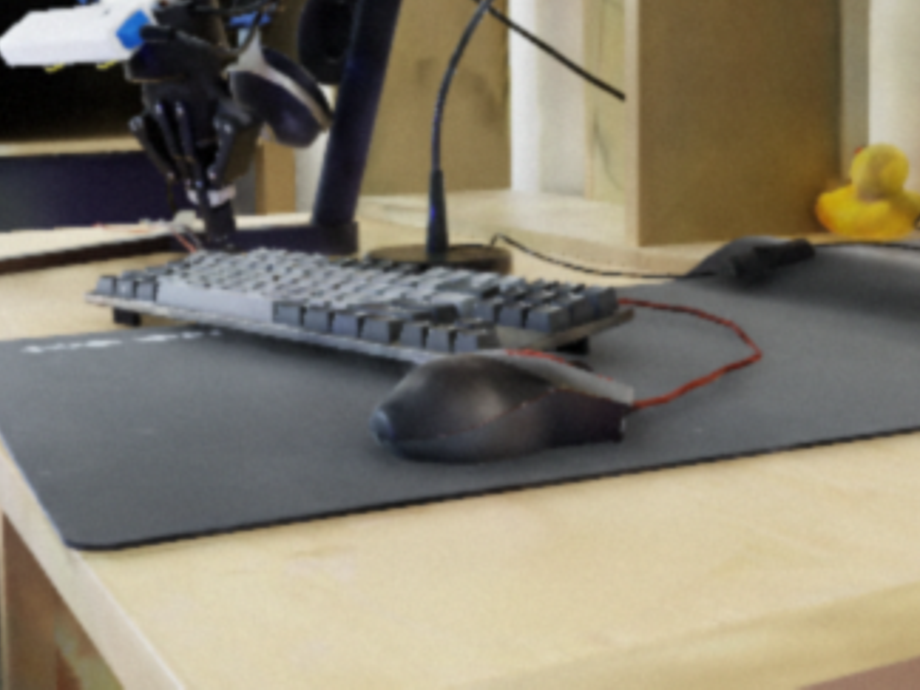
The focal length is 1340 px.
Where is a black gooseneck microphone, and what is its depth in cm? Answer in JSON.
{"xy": [461, 259], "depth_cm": 102.7}
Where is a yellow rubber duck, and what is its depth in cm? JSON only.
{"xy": [870, 185], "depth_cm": 113.1}
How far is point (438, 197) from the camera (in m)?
1.068
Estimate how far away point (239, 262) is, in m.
0.924
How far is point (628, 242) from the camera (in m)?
1.126
